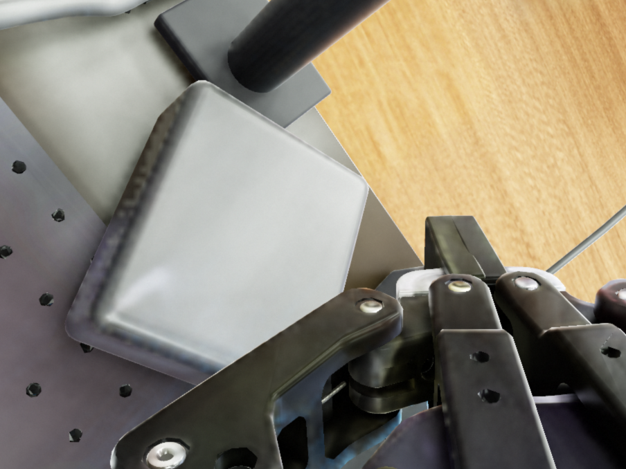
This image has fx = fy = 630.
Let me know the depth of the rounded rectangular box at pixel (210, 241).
The camera is 25.0 centimeters from the rounded rectangular box at pixel (210, 241).
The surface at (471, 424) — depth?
About 8.2 centimeters from the camera.
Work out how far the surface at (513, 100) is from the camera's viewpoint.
That's 163.4 centimeters.
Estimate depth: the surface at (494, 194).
It's about 154.9 centimeters away.
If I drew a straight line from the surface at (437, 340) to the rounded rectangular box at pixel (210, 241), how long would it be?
16.1 centimeters
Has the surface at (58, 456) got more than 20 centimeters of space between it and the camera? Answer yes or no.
yes
